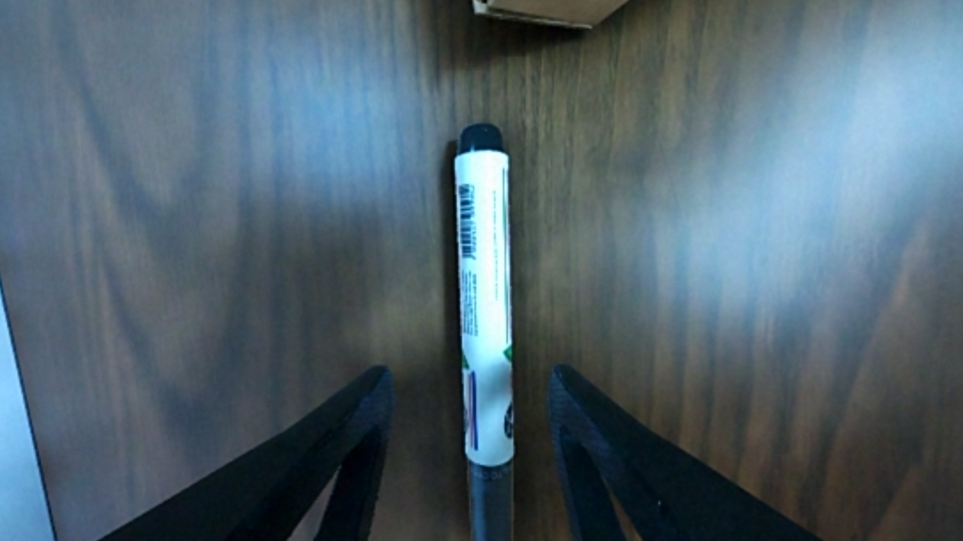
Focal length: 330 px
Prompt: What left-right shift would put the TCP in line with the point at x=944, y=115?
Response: 0.122 m right.

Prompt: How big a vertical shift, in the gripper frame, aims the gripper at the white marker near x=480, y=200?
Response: 0.046 m up.

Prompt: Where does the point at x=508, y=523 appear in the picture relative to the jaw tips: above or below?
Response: Below.

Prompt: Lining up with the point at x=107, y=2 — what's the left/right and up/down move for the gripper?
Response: 0.144 m left, 0.108 m up.

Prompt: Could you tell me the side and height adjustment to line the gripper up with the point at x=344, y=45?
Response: 0.044 m left, 0.090 m up.

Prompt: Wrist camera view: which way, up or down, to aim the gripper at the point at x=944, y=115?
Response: Up.

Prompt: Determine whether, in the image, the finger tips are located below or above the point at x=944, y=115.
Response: Below.

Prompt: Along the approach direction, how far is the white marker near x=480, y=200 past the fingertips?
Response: Approx. 0.023 m.

